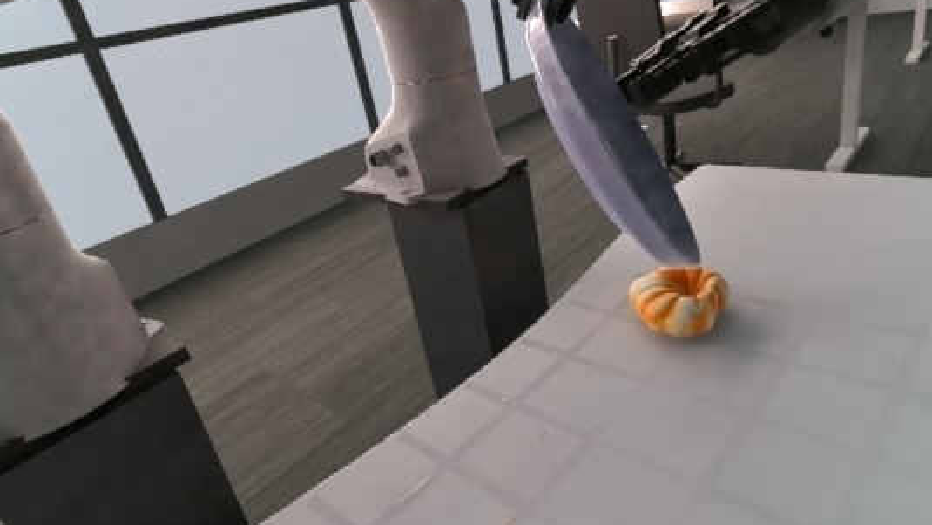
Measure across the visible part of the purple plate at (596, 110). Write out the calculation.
Physical span ≈ 16.6 cm
Edges: (529, 14), (681, 268)
Apparent span = √((681 - 529)² + (268 - 14)²) = 296 px
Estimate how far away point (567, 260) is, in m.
2.39
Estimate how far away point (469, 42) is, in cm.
74.0
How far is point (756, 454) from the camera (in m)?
0.47
